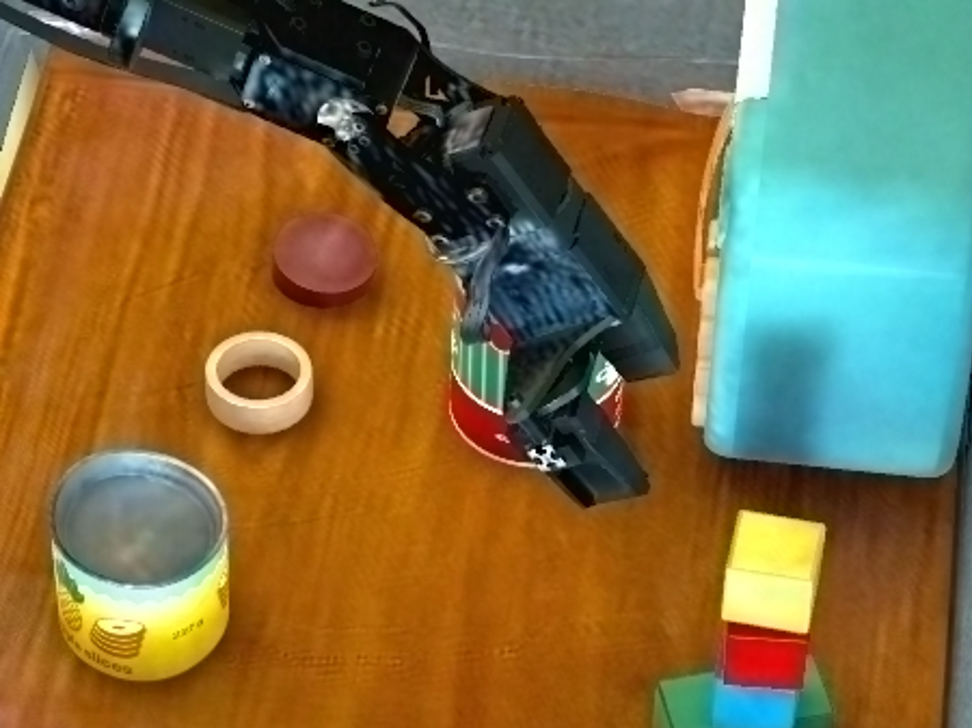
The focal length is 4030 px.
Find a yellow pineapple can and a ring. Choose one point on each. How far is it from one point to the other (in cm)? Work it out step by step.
Yellow pineapple can: pixel (124, 595), depth ≈ 145.7 cm
Ring: pixel (230, 415), depth ≈ 157.1 cm
Gap across the image ≈ 7.4 cm
Depth gap = 157.1 − 145.7 = 11.4 cm
Total distance = √(gap across the image² + depth gap²) = √(7.4² + 11.4²) = 13.6 cm
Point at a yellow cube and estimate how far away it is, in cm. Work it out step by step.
Pixel: (754, 590)
Edges: (763, 626), (782, 516)
Size in the image = √((782 − 763)² + (626 − 516)²) = 112 px
Actual size ≈ 3.9 cm
Distance from the camera = focal length × actual size ÷ size in the image = 4030 × 3.9 ÷ 112 = 140.3 cm
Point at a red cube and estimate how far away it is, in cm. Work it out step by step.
Pixel: (741, 655)
Edges: (724, 652), (805, 661)
Size in the image = √((805 − 724)² + (661 − 652)²) = 81 px
Actual size ≈ 2.9 cm
Distance from the camera = focal length × actual size ÷ size in the image = 4030 × 2.9 ÷ 81 = 144.3 cm
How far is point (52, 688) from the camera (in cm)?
149.0
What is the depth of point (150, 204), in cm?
165.1
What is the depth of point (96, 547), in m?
1.472
